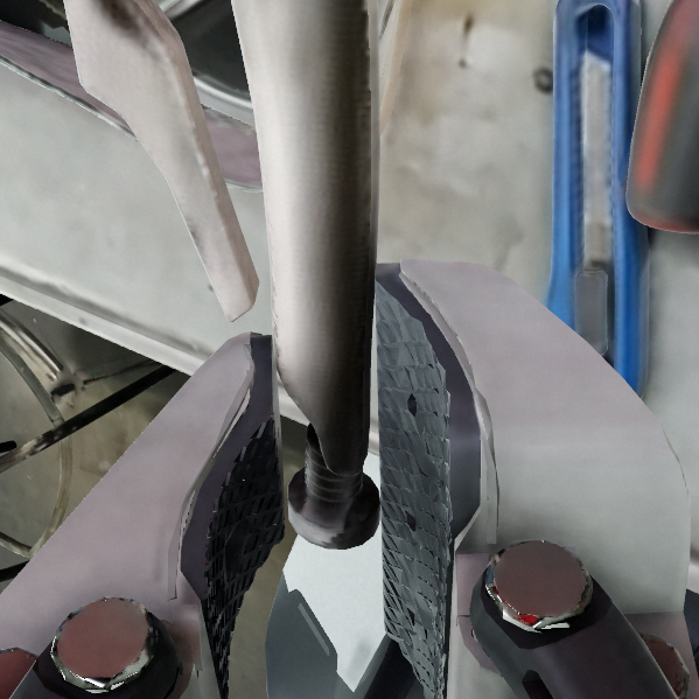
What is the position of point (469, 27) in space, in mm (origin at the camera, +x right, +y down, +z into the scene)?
(38, -103, 330)

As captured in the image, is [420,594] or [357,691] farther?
[357,691]

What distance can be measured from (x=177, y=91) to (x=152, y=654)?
0.049 meters

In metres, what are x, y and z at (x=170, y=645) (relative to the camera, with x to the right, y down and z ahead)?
(-0.014, 0.023, 0.083)

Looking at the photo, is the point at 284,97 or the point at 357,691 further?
the point at 357,691

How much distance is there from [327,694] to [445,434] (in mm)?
1065

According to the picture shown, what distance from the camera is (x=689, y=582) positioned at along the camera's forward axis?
1.134 ft

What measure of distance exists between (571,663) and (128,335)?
0.399 metres

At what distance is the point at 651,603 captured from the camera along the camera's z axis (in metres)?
0.092

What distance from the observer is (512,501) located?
0.085m

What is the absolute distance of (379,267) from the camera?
10.0cm

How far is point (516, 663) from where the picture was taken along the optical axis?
7.5cm

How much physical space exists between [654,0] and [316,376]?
23.0 centimetres

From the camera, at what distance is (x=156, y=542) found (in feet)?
0.323

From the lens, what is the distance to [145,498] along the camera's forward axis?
10.2cm

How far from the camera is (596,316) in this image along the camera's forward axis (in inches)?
12.56

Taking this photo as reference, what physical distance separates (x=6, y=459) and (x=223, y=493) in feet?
4.249

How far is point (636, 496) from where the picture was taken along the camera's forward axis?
0.085m

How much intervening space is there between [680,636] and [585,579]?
0.062ft

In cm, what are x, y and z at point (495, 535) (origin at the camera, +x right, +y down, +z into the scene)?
(1.2, 1.5, 8.6)

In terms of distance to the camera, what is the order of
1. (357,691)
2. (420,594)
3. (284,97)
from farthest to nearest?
(357,691) > (420,594) > (284,97)

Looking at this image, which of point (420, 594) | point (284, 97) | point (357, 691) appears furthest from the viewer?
point (357, 691)
